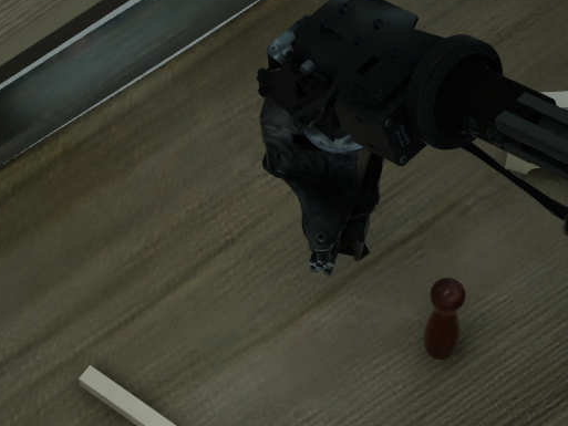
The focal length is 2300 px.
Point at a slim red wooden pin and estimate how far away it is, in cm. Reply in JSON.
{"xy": [443, 345], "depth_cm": 120.0}
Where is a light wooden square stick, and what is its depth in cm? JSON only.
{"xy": [133, 407], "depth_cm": 120.0}
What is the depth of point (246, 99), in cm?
129.5
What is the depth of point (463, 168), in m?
1.271
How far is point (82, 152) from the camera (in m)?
1.282
